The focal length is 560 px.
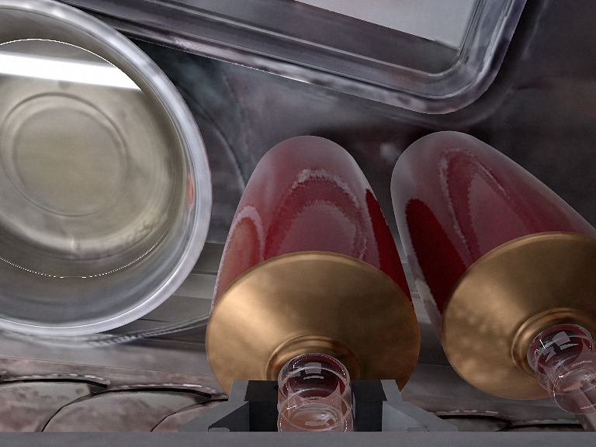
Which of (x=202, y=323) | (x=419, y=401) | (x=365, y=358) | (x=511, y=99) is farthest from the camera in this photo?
(x=419, y=401)

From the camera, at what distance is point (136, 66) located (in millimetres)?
292

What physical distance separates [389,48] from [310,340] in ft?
0.718

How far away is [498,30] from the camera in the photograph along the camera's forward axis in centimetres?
32.0

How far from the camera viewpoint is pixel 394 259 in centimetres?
21.7

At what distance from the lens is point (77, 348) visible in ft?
1.254

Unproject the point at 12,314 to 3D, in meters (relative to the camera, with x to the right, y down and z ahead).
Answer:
(-0.182, 0.058, 0.359)

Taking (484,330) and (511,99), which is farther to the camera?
(511,99)

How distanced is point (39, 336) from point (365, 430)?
0.936ft

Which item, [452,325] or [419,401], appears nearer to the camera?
[452,325]

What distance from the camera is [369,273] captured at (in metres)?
0.191

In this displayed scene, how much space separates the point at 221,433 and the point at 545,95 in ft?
1.019

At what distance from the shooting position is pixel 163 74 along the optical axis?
294mm

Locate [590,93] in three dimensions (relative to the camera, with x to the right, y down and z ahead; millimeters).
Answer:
(184, -82, 355)

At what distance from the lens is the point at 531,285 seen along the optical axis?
0.674ft

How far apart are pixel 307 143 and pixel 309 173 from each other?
57 mm

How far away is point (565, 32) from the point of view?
0.339m
